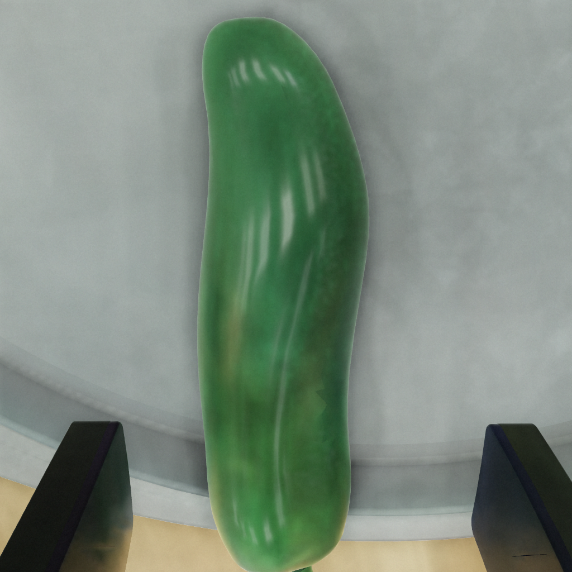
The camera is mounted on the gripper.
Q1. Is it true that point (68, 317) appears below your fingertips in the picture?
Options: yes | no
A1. no

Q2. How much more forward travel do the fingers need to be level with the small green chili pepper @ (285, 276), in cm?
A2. 1.0 cm

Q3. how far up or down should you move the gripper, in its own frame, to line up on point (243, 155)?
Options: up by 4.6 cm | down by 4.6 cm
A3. up by 4.6 cm

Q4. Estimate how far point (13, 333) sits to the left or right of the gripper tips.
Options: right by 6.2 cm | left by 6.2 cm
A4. left by 6.2 cm

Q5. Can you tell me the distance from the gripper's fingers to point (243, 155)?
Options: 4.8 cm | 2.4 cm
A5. 4.8 cm

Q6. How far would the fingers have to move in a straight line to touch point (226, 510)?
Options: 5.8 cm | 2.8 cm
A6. 2.8 cm

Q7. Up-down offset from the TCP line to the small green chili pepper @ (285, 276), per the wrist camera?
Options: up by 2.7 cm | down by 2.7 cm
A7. up by 2.7 cm

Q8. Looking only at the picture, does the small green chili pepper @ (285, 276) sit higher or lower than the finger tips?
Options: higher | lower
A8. higher

